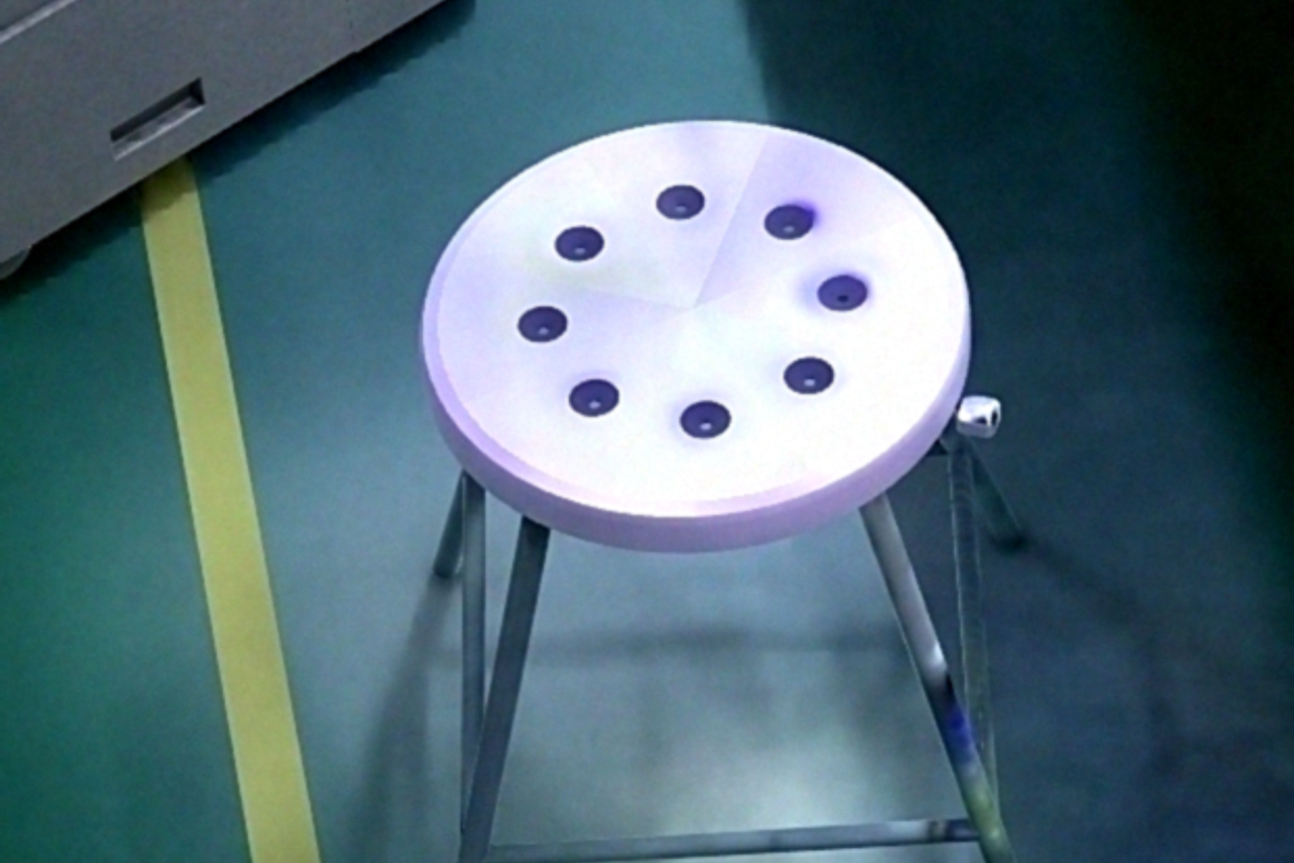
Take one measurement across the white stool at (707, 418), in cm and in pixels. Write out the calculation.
Actual size ≈ 43.2 cm
Edge pixels: (690, 121), (733, 854)
Apparent size = √((733 − 690)² + (854 − 121)²) = 734 px
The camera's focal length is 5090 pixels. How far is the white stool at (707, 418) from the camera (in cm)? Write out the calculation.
Distance from the camera = focal length × actual size ÷ apparent size = 5090 × 43.2 ÷ 734 = 299.6 cm
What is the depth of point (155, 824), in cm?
320.1
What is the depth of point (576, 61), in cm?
364.0
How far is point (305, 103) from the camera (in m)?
3.625
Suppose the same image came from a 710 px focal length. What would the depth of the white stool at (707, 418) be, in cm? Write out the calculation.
Distance from the camera = focal length × actual size ÷ apparent size = 710 × 43.2 ÷ 734 = 41.8 cm
